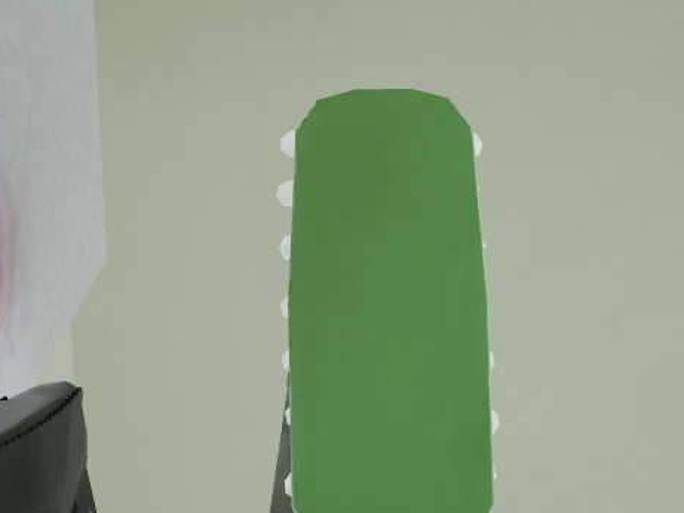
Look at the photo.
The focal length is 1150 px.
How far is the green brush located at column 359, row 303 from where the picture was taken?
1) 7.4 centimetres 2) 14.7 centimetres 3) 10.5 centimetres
2)

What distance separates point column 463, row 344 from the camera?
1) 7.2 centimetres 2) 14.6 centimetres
2)

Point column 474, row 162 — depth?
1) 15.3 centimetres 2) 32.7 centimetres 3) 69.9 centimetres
1)

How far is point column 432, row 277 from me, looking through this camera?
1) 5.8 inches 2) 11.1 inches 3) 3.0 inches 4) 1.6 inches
1)

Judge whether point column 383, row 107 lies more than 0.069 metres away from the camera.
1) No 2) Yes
2)

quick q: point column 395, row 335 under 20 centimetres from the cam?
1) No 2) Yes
2)

